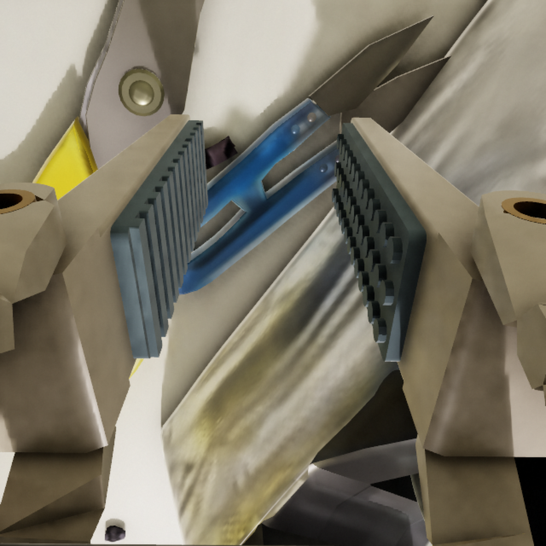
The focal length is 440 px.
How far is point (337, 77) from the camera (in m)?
0.115
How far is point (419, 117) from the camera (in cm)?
12.1
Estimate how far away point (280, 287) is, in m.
0.139
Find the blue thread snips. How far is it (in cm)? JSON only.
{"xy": [279, 200], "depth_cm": 12.7}
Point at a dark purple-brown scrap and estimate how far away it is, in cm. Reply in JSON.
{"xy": [224, 150], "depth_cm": 12.0}
